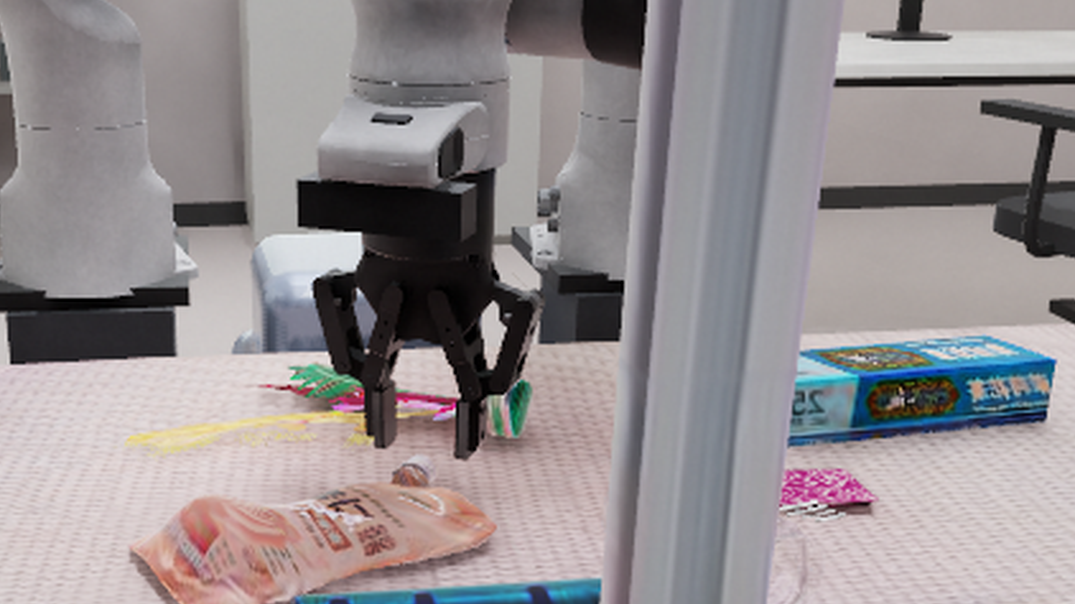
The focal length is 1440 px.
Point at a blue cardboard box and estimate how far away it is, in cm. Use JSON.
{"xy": [956, 398], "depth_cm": 96.0}
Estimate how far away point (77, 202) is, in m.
1.21
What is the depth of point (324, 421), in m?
0.95
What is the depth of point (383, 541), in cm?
77.0
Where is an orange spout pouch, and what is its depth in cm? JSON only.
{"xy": [312, 533], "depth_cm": 76.9}
